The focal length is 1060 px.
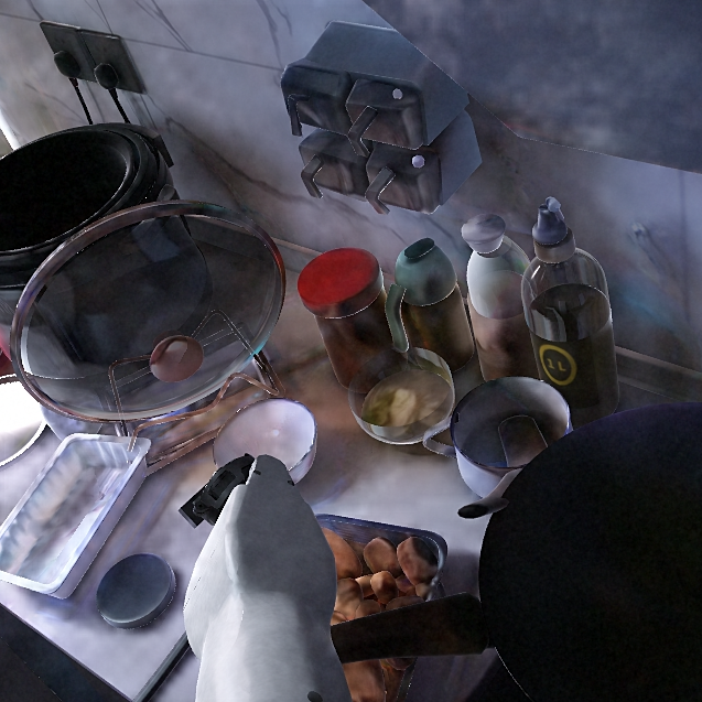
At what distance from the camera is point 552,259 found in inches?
41.86

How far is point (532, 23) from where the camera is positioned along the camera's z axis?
2.145 feet

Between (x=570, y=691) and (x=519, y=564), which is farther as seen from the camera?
(x=519, y=564)

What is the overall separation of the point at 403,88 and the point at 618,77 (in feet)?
1.224

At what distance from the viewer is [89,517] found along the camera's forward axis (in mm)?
1306

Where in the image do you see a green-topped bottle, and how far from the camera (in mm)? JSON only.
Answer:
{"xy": [445, 322], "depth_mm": 1259}

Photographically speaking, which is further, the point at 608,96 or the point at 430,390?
the point at 430,390

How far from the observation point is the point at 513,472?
1.095 meters

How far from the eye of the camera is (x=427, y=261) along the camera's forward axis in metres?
1.216

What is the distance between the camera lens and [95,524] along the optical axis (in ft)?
4.062

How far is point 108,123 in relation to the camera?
148.4 cm

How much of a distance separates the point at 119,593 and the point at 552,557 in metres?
0.506

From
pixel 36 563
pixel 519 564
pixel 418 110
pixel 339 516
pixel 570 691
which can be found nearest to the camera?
pixel 570 691

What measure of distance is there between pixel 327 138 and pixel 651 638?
0.608 meters

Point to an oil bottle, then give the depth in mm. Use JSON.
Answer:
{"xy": [557, 319], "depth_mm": 1088}

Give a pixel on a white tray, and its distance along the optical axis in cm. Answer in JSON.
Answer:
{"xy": [82, 490], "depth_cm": 134.1}

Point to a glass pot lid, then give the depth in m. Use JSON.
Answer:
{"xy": [116, 337], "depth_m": 1.193}

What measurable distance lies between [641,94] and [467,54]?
0.129m

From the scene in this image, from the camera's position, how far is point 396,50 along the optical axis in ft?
3.494

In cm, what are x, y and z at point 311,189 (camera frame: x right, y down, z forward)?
(-4.3, -17.6, 115.6)

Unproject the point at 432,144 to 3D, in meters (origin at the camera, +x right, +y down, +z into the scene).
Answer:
(0.083, -0.211, 1.089)
